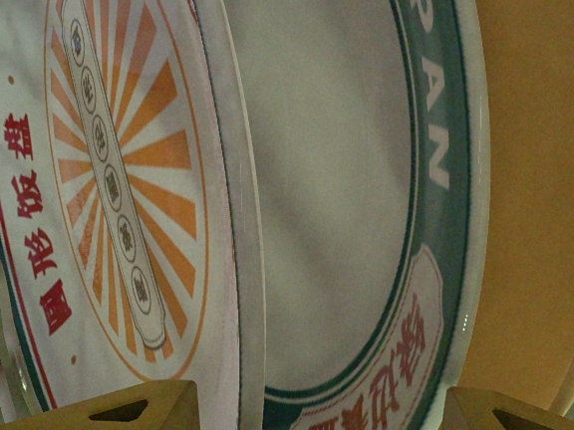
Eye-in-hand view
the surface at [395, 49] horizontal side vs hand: Right.
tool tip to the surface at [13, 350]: 3in.
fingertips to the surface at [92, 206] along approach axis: 3in.
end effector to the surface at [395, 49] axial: 2in.
